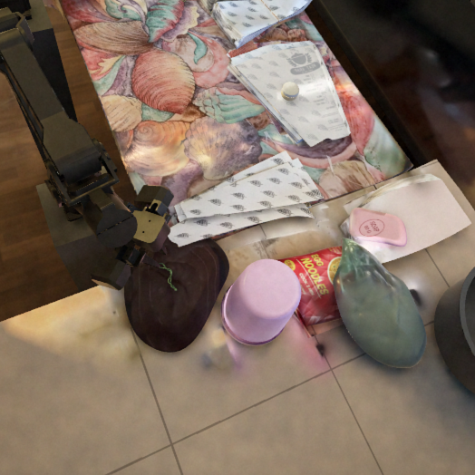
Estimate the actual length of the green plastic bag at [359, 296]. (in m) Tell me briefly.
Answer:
close to 0.250 metres
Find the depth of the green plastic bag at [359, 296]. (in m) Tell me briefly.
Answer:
Maybe 0.824 metres.
